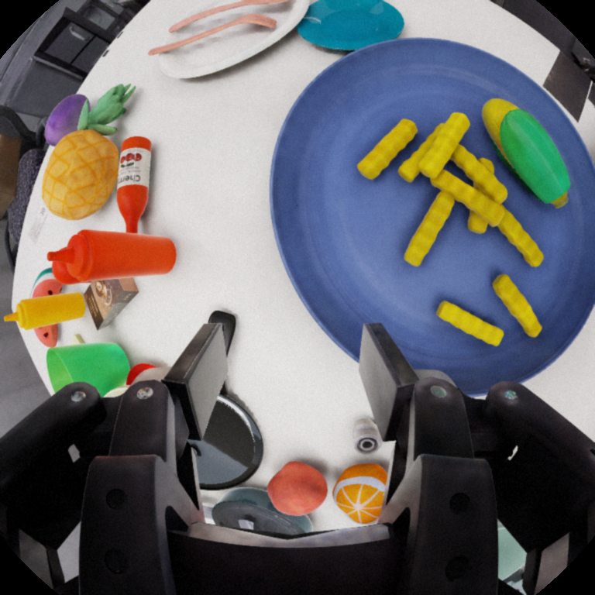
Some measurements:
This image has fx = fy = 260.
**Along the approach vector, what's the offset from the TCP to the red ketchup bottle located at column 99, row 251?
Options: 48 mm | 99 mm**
48 mm

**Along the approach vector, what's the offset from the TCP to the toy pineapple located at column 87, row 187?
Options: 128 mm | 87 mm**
128 mm

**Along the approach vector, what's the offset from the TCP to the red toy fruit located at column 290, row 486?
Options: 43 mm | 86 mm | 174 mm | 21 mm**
21 mm

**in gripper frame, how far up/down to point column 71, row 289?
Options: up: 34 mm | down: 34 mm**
down: 34 mm

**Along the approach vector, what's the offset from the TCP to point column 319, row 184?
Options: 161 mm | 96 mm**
96 mm

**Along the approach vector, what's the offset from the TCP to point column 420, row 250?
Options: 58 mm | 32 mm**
58 mm

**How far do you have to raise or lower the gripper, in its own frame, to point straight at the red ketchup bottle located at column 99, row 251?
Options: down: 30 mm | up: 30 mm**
up: 30 mm

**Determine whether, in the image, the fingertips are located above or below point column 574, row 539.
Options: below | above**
above

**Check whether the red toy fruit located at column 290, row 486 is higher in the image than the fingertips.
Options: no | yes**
no

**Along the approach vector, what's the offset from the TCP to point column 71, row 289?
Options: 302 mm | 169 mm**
169 mm

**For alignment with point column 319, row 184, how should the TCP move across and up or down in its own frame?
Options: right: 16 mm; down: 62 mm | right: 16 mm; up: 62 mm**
right: 16 mm; up: 62 mm

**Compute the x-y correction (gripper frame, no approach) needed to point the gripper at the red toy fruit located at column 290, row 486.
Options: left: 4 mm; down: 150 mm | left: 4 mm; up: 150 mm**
left: 4 mm; down: 150 mm

